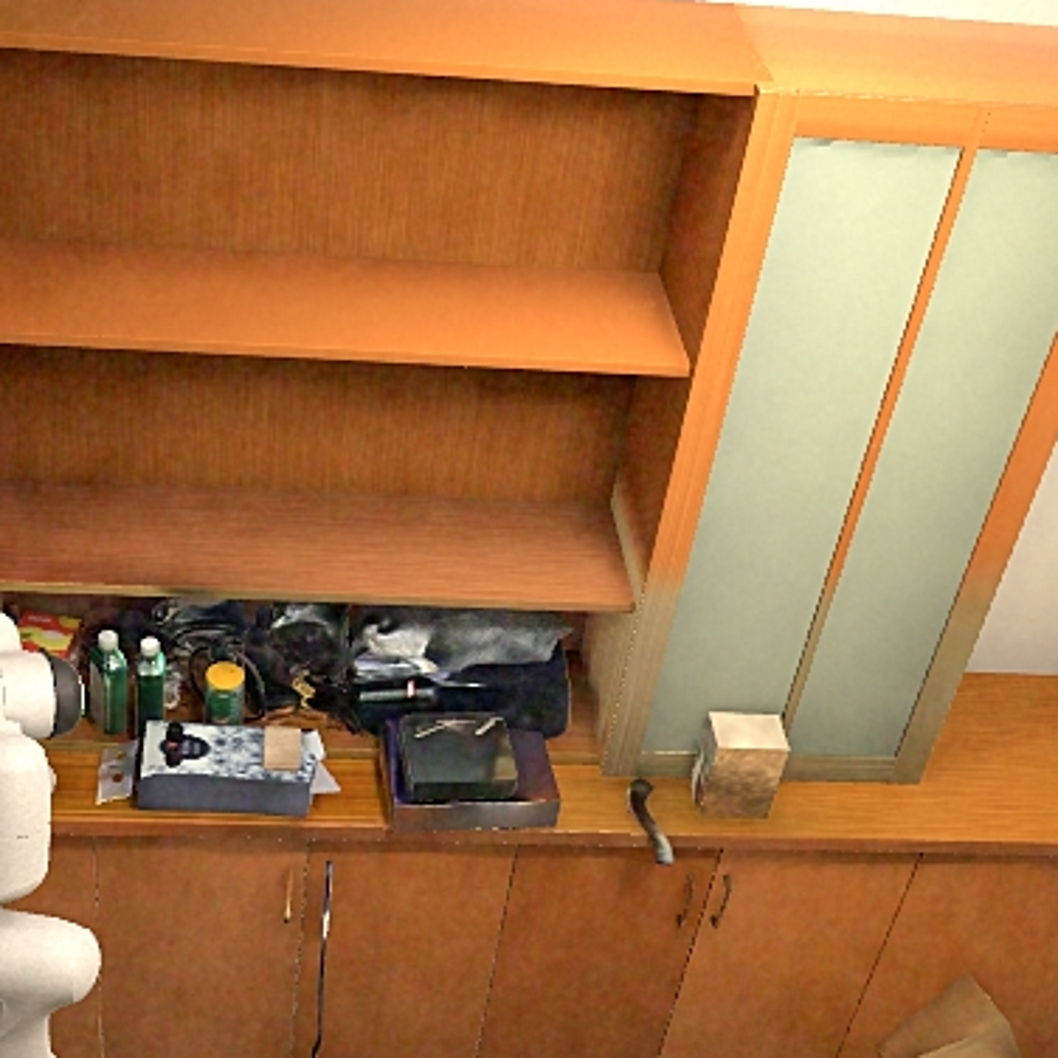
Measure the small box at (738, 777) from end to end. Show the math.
Real size ≈ 18.1 cm
Edge pixels: (736, 815), (743, 715)
Size in pixels = √((743 − 736)² + (815 − 715)²) = 100 px
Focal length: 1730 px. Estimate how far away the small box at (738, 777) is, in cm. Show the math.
Depth = focal length × real size / size in pixels = 1730 × 18.1 / 100 = 313.1 cm
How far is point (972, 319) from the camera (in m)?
2.486
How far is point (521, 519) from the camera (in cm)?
297.8
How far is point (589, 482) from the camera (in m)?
3.006
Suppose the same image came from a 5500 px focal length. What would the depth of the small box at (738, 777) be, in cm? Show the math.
Depth = focal length × real size / size in pixels = 5500 × 18.1 / 100 = 995.5 cm
